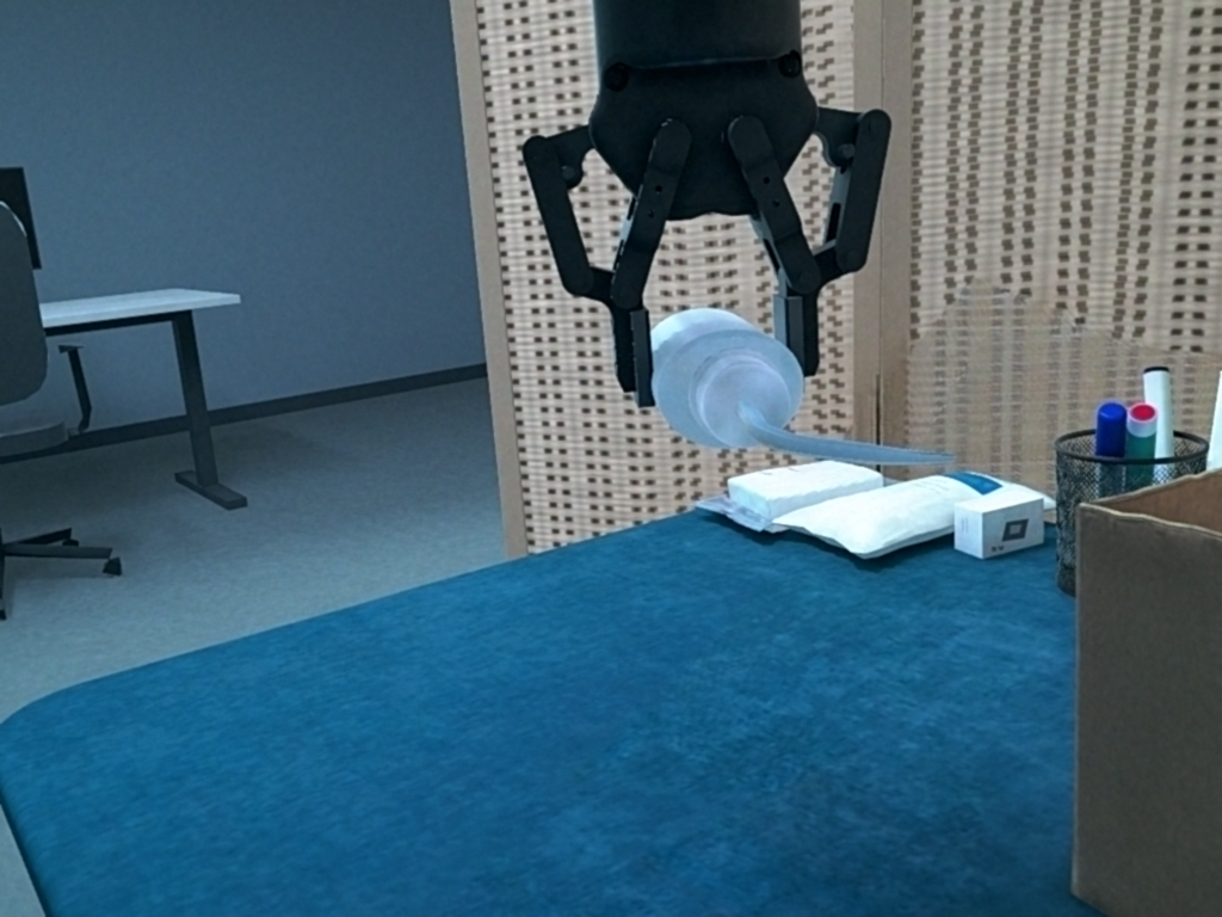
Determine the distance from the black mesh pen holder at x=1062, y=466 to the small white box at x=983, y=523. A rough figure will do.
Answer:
Approximately 10 centimeters
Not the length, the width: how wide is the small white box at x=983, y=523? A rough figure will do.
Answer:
Approximately 4 centimeters
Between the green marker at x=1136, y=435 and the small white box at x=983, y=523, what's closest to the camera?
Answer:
The green marker
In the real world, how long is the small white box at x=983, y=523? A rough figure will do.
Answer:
Approximately 6 centimeters
